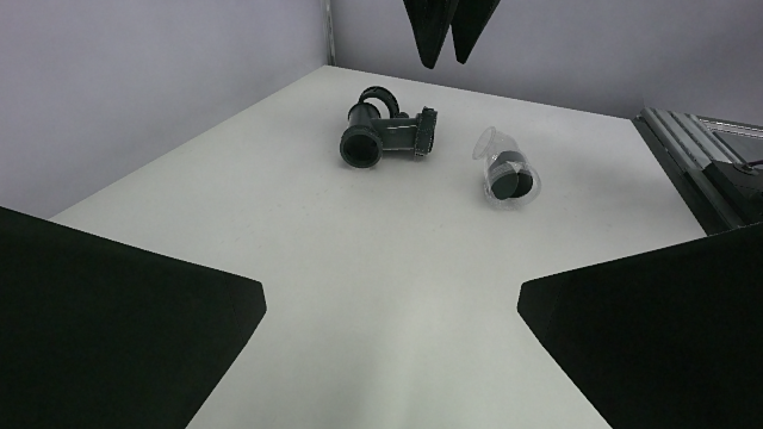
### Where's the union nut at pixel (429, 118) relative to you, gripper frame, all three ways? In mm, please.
Right by 61 mm, up by 61 mm and forward by 271 mm

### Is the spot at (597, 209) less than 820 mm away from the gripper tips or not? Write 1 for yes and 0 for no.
1

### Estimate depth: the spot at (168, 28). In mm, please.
305 mm

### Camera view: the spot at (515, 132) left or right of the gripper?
Right

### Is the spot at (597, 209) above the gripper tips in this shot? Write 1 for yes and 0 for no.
1

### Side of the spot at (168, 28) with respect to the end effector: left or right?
Left

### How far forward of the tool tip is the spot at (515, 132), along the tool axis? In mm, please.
374 mm

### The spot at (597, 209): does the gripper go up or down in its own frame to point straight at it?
Down

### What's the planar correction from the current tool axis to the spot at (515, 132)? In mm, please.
Right by 235 mm and up by 43 mm

